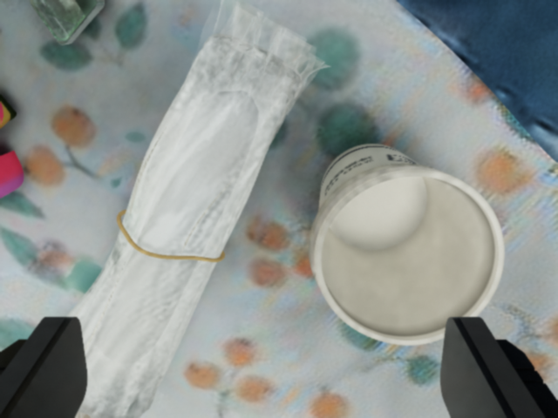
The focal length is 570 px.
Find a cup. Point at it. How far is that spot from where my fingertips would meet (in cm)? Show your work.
Where the fingertips would meet: pixel (263, 336), depth ≈ 14.0 cm
Cup: pixel (398, 263), depth ≈ 28.9 cm
Forward = object depth - fingertip depth = 28.9 - 14.0 = 14.9 cm
Right of the fingertips ≈ 6.5 cm
Down from the fingertips ≈ -0.4 cm
Total distance = √(forward² + right² + down²) = √(14.9² + 6.5² + (-0.4)²) = 16.3 cm
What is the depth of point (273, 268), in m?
0.330
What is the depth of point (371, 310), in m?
0.253
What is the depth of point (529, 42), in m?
0.288
